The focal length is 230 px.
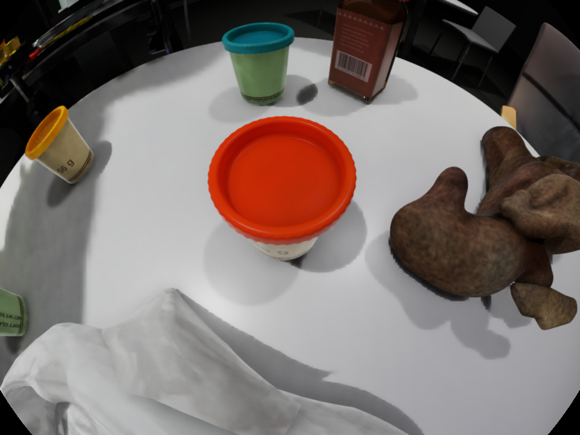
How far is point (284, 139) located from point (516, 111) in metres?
1.020

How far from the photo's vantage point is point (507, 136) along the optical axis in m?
0.126

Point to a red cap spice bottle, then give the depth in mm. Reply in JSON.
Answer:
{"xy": [360, 59], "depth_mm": 139}

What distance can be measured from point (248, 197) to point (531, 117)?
1083 mm

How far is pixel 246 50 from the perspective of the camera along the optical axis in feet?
0.387

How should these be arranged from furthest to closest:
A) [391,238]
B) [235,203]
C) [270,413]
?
[391,238] → [235,203] → [270,413]

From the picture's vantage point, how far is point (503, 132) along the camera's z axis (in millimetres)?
132

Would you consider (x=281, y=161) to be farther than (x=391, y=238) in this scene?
No

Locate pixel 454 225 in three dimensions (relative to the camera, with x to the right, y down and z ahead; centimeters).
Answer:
(7.0, 0.4, 8.2)

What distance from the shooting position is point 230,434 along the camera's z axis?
4.3cm

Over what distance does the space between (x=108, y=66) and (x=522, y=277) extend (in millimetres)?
551

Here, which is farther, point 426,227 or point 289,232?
point 426,227

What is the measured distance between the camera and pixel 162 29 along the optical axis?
19.0 centimetres

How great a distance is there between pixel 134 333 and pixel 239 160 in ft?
0.261

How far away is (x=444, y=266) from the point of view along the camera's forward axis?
3.34 inches

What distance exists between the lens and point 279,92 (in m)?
0.164

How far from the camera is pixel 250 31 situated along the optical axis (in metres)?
0.138

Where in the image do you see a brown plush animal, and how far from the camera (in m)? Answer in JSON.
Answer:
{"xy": [523, 209], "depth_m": 0.062}

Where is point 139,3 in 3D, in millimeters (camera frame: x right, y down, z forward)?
(-196, -278, 162)
